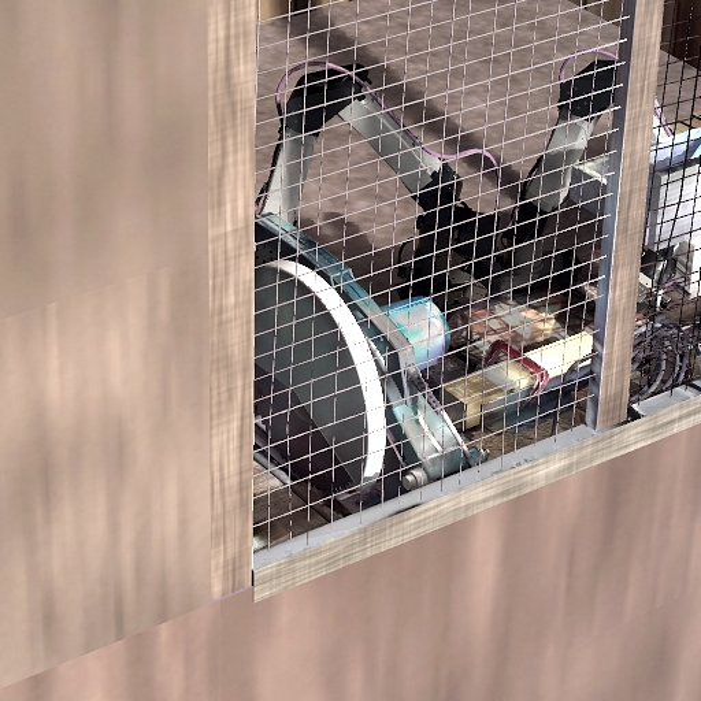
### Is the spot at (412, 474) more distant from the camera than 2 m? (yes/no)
yes

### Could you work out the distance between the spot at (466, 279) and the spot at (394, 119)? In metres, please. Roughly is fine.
0.3

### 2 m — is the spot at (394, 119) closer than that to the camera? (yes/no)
no

